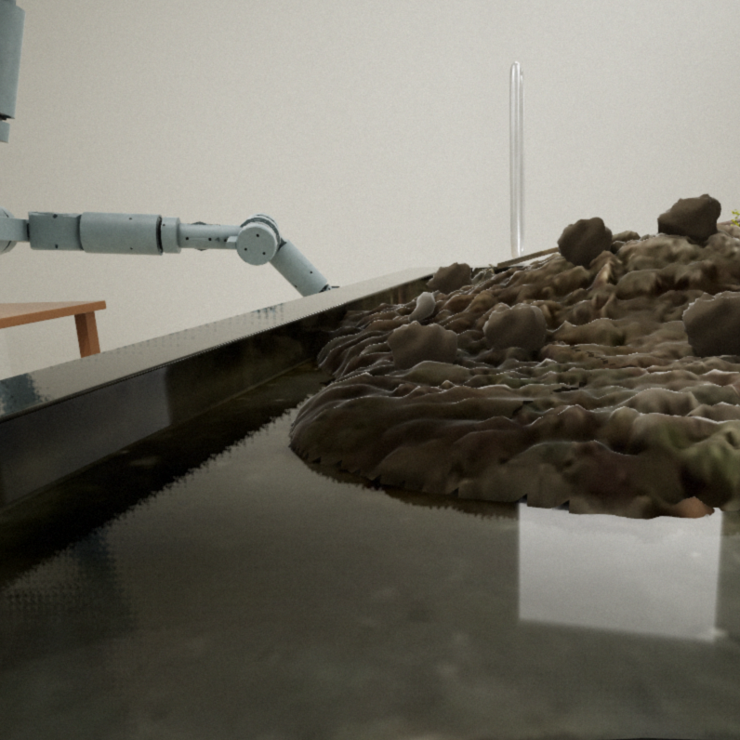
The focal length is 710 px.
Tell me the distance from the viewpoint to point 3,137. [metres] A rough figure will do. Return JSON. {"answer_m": 0.85}
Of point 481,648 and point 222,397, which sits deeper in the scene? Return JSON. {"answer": "point 222,397"}
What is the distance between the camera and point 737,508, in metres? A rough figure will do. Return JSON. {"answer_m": 0.14}
